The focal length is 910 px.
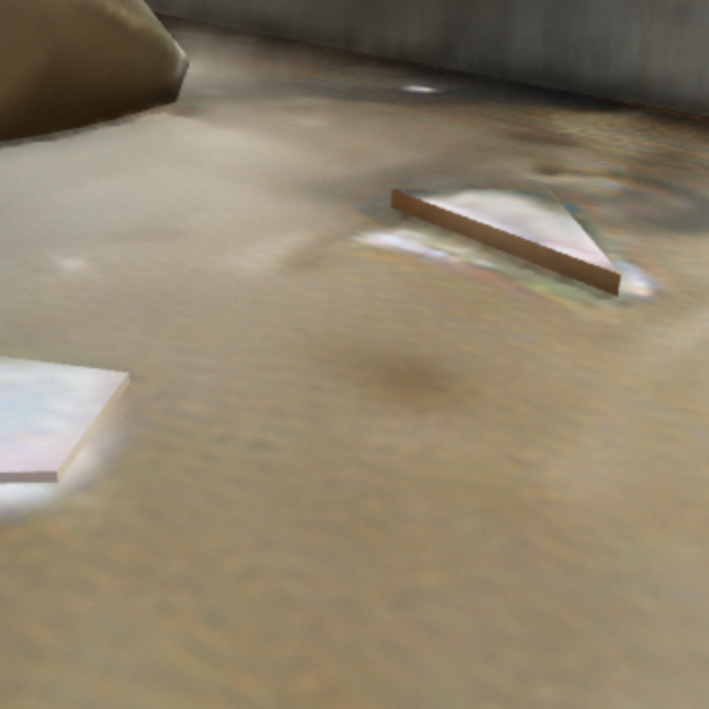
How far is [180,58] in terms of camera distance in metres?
0.158

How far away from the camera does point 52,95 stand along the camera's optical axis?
5.49 inches

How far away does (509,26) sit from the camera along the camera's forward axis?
18.6cm

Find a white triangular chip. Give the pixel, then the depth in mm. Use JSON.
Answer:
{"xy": [532, 239], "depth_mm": 99}

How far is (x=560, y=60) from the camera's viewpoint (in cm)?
18.0

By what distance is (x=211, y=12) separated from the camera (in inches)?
9.77

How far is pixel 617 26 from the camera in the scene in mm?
170

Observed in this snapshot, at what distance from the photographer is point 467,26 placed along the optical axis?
19.3cm

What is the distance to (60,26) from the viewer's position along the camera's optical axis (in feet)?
0.450

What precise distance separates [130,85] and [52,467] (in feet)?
0.335

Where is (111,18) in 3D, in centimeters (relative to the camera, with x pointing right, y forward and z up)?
(-3.7, 14.3, 5.2)

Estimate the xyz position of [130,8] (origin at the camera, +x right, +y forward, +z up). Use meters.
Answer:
(-0.035, 0.146, 0.054)
